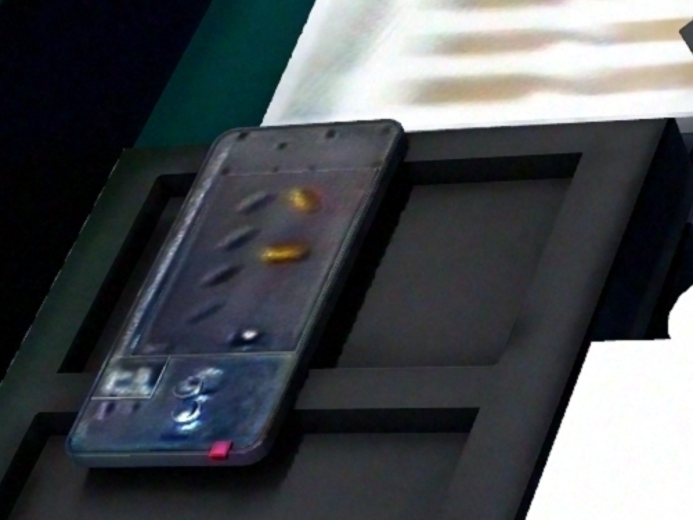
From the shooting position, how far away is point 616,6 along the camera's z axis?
63.35 inches

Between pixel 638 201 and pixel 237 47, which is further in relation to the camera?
pixel 237 47

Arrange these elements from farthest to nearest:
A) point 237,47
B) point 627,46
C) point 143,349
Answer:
point 237,47 → point 627,46 → point 143,349

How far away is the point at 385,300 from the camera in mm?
1225

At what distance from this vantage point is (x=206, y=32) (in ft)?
5.907

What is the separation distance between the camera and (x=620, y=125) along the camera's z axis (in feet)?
4.054

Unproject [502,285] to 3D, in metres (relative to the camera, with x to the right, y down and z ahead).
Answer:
(0.052, 0.008, 1.210)

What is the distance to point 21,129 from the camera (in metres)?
1.793

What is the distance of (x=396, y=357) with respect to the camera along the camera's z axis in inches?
47.28

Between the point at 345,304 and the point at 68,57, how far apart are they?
623mm

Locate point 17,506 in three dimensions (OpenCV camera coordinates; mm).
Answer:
(-109, 82, 1211)

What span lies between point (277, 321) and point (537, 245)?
3.58 inches

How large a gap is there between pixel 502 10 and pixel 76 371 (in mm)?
443

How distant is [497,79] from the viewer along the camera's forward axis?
160.0 cm

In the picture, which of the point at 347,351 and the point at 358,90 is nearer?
the point at 347,351

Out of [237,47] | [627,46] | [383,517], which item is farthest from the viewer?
[237,47]

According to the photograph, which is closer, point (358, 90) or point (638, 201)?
point (638, 201)

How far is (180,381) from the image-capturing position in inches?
47.29

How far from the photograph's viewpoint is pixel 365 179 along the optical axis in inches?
49.23

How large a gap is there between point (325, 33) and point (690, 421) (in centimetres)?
93.1

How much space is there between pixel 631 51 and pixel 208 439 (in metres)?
0.463

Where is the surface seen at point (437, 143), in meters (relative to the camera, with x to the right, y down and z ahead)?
(0.032, -0.040, 1.264)

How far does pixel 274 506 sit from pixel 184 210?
149 mm
